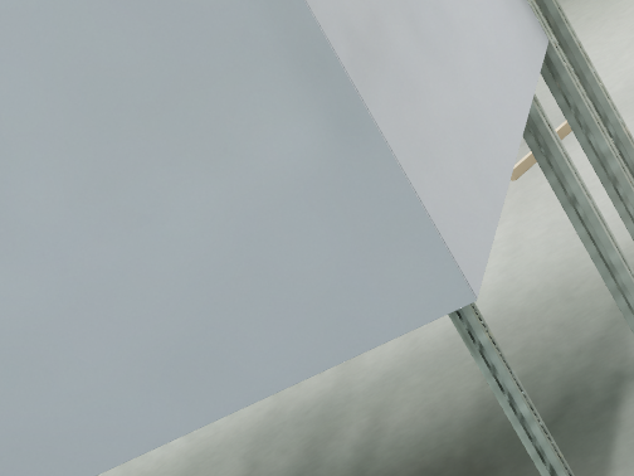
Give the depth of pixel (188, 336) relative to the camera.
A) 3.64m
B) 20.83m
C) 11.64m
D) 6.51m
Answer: A
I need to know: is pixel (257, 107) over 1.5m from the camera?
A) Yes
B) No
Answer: A
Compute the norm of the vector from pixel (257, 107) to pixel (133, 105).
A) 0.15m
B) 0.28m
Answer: A
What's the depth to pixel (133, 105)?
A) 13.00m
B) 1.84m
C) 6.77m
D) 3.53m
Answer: D
